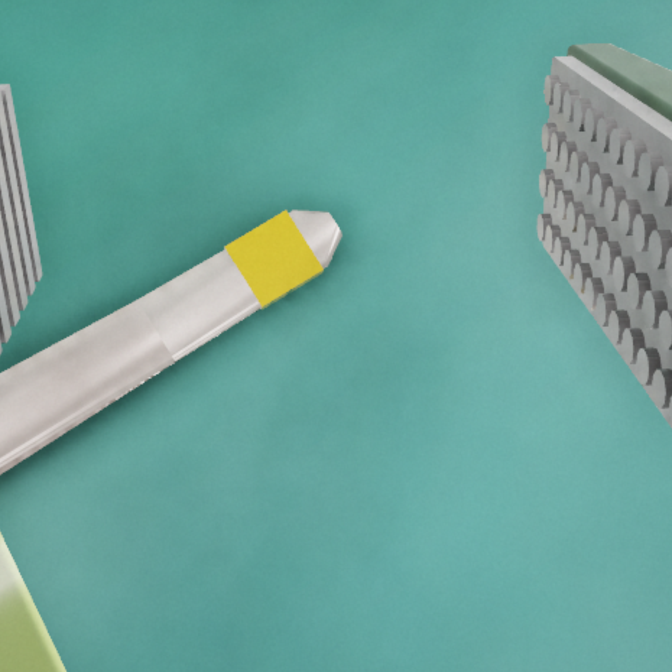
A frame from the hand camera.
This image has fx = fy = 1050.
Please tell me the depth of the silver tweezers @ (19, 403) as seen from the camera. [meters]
0.138m
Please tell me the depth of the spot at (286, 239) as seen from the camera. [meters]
0.146m
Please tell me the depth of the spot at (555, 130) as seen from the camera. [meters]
0.116m
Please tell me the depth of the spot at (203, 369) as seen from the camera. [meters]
0.147m
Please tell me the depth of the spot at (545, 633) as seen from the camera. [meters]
0.145m
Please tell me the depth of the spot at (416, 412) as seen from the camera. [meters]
0.148m
